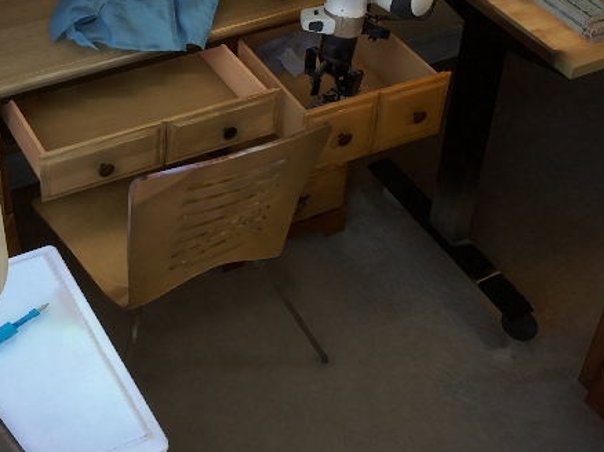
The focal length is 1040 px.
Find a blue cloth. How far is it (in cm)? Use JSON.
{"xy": [153, 8], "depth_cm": 219.9}
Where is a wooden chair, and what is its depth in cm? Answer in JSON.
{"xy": [170, 225], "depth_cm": 186.3}
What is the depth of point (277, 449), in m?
2.275
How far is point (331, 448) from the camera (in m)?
2.281
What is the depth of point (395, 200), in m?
2.881
